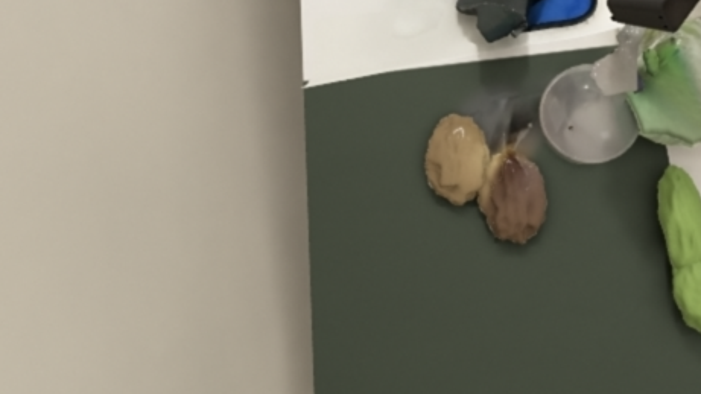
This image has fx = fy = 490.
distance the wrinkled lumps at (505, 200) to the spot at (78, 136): 524 mm.
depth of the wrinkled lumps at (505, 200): 730 mm.
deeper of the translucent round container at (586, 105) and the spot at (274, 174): The spot at (274, 174).
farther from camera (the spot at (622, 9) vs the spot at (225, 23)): The spot at (225, 23).
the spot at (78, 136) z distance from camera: 623 mm.
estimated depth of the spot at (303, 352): 1007 mm.
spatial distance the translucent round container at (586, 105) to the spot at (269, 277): 608 mm.
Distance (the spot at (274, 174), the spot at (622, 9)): 744 mm.
